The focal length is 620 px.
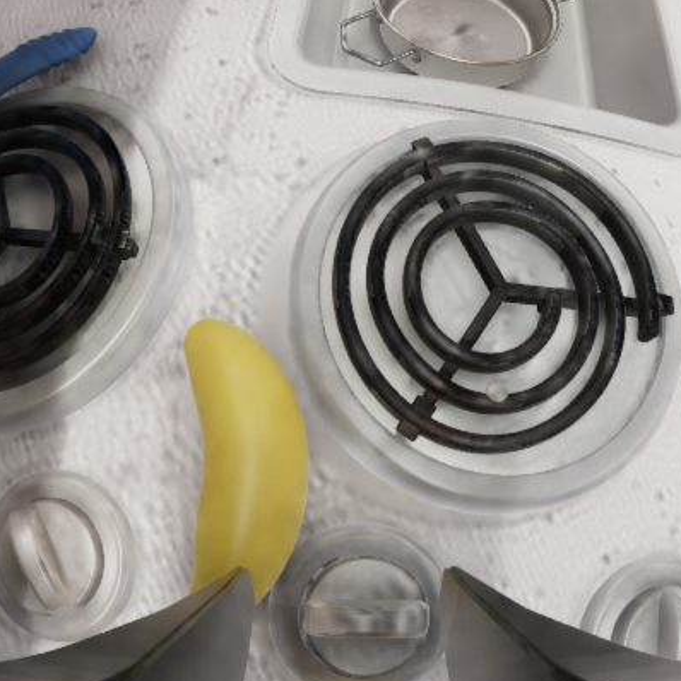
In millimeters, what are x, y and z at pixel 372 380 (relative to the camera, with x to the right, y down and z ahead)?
(9, 11, 169)

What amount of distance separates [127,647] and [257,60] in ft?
0.709

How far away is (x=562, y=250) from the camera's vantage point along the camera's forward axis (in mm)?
184

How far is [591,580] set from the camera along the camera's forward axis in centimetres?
16.9

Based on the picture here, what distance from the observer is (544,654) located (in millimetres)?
62

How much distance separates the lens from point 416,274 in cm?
17.7

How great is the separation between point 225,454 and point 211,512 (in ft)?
0.049

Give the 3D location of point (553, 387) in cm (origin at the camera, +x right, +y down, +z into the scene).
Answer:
(6.0, 1.2, 16.7)

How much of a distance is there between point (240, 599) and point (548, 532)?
105mm

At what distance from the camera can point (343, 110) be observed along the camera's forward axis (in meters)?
0.217

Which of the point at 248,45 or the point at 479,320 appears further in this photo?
the point at 248,45

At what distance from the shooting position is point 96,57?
0.228 metres

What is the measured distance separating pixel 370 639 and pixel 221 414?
0.073m

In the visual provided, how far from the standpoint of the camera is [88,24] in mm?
234

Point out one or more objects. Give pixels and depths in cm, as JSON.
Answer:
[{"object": "stove knob", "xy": [370, 591], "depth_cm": 15.9}, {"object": "silver metal pot", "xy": [481, 26], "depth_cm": 31.3}, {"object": "yellow banana", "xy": [245, 425], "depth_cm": 15.3}]

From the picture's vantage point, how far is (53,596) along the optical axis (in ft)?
0.494
